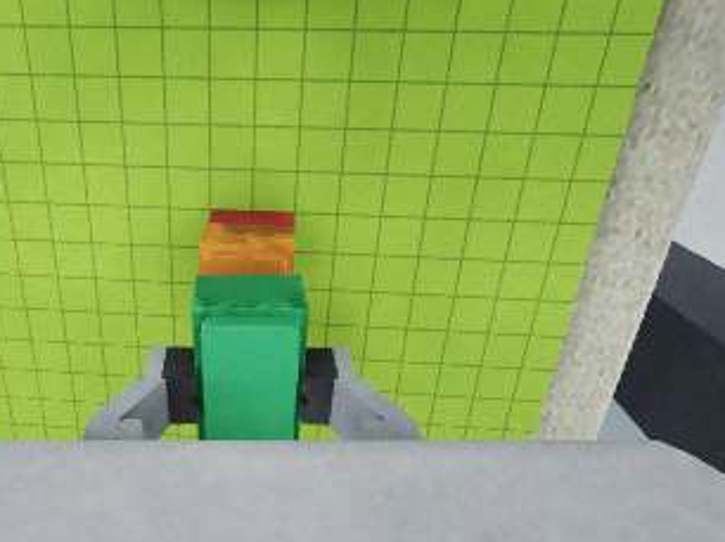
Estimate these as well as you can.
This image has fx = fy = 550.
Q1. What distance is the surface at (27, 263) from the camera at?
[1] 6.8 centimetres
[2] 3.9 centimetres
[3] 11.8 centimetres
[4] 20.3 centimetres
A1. [4] 20.3 centimetres

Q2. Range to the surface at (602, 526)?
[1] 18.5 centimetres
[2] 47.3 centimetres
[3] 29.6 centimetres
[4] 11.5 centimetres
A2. [4] 11.5 centimetres

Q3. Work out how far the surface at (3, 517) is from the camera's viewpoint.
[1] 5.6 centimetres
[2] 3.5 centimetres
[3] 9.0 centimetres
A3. [3] 9.0 centimetres

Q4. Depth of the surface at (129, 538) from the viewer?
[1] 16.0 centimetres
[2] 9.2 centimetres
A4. [2] 9.2 centimetres

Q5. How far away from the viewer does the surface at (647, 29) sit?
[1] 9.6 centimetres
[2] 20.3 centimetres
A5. [2] 20.3 centimetres

